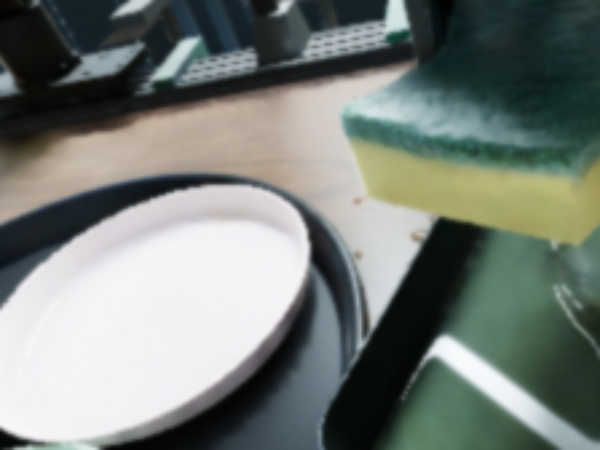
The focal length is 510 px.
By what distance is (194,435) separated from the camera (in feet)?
0.757

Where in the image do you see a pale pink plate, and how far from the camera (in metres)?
[129, 325], 0.304 metres

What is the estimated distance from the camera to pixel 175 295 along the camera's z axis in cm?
31.2

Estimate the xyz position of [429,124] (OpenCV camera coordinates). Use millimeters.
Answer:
(32, -23, 127)

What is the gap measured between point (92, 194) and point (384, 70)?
265mm

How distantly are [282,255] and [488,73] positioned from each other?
0.639ft

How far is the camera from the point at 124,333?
0.299m

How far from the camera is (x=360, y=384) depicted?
0.181m

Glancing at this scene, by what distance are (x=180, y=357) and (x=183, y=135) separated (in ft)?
0.931

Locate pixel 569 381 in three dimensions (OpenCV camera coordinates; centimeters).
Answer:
(10.6, 6.1, 17.9)

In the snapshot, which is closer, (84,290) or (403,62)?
(84,290)

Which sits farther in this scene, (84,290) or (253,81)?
(253,81)

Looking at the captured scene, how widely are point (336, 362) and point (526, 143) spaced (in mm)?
155

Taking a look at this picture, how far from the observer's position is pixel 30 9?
0.572 m

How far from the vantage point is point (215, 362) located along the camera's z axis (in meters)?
0.257

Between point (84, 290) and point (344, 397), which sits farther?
point (84, 290)

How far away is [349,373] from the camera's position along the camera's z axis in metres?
0.177

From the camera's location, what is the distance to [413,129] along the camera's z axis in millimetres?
128
